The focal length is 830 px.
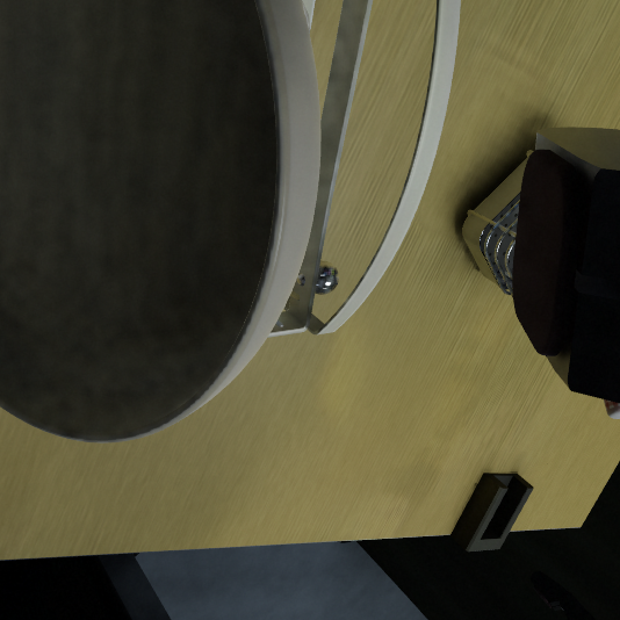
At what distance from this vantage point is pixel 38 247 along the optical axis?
12.36 inches

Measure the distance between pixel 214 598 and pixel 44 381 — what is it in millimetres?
1674

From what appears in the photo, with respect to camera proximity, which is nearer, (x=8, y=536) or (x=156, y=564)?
(x=8, y=536)

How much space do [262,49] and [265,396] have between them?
37.2 centimetres

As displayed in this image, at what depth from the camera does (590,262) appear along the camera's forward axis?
0.115 metres

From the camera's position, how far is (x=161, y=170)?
26.7cm

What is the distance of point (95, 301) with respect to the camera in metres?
0.303

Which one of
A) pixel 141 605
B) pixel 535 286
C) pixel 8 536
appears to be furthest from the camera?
pixel 141 605

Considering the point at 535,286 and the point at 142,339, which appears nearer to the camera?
the point at 535,286

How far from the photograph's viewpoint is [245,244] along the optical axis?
25.5cm

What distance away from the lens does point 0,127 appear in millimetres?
308

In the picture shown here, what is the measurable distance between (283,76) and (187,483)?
42.7 centimetres

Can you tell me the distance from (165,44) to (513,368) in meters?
0.549

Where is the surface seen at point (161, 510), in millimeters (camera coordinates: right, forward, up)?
(-102, 573, -138)

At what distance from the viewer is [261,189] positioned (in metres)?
0.245

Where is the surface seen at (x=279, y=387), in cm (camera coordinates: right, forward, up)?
(-2.2, 58.1, -5.4)

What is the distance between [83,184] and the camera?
0.952ft
